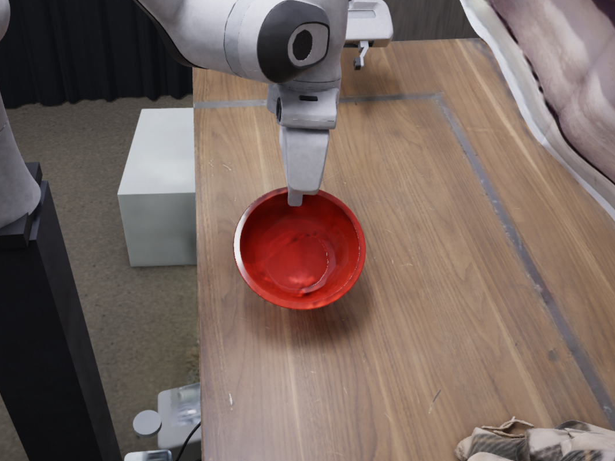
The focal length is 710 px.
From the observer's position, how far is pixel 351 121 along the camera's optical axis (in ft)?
4.191

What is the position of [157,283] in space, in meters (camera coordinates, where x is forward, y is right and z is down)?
(2.145, -0.455, 0.160)

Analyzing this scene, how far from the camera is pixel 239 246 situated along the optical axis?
2.898ft

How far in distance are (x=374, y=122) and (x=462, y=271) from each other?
1.247 ft

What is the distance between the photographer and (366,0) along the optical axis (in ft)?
3.997

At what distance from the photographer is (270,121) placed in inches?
49.99

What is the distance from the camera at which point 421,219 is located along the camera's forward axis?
3.569 ft

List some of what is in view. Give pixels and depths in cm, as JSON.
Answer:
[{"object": "red bowl", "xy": [302, 240], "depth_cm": 94.9}]

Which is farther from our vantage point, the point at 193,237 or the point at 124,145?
the point at 124,145

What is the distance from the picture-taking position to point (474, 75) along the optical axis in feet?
4.627

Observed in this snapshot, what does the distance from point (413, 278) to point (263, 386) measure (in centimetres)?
27.2

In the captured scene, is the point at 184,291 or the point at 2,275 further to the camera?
the point at 184,291

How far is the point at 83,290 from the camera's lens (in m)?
2.113

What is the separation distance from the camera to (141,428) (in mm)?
1404

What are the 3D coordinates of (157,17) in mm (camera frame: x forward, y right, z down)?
(751, -161, -228)

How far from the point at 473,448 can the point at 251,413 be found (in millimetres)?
250

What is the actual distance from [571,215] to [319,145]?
0.502m

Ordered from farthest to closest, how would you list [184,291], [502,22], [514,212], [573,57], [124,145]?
1. [124,145]
2. [184,291]
3. [502,22]
4. [573,57]
5. [514,212]
